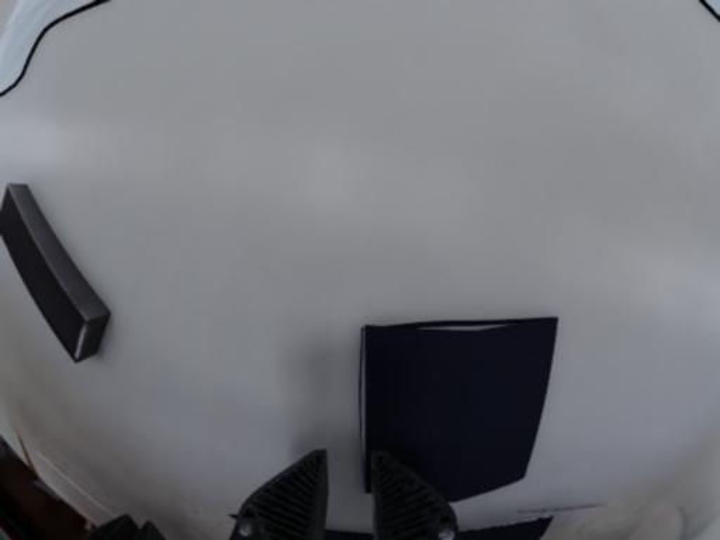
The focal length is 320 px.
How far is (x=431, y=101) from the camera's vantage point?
5.14 inches

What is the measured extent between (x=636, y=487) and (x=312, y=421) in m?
0.270

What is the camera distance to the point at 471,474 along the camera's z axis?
0.452 ft

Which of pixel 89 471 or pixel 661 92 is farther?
pixel 89 471

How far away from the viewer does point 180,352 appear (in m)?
0.156

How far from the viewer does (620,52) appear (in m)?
0.114

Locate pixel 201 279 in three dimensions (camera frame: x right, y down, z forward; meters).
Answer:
(-0.081, 0.005, 0.149)

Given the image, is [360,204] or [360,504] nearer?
[360,204]

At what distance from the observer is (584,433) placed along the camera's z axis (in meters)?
0.144

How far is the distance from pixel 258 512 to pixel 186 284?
4.59 inches

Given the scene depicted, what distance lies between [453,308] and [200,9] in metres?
0.225

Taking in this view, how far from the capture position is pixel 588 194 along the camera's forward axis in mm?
129

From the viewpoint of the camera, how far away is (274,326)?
0.489 feet

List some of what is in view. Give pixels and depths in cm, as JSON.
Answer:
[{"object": "black rectangular bar", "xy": [21, 215], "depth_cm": 13.4}, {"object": "dark navy folded sheet", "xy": [483, 371], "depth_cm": 12.9}]

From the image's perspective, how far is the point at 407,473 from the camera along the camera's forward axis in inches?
3.86

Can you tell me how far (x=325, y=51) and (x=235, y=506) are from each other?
0.937ft

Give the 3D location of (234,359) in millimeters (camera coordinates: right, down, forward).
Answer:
(-66, 47, 153)

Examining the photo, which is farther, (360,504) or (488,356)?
(360,504)
